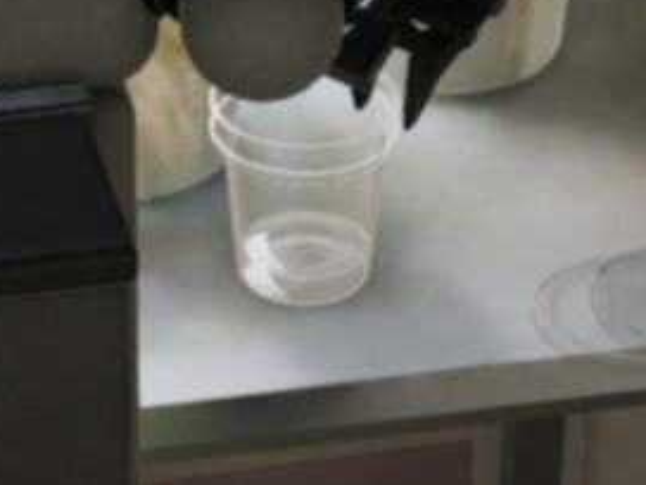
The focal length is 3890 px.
| depth of the clear plastic cup at column 281, row 238 (m) | 2.39 |
| far object the spot at column 564, row 72 vs the spot at column 383, row 43 | spot at column 564, row 72 |
| the spot at column 632, row 15 vs the spot at column 295, row 29 depth delta (m) | 0.90 |
| range to the spot at column 167, row 317 (m) | 2.41 |
| distance from camera to the spot at column 564, row 139 (m) | 2.60 |
| the spot at column 549, row 467 depth from viewpoint (m) | 3.00 |
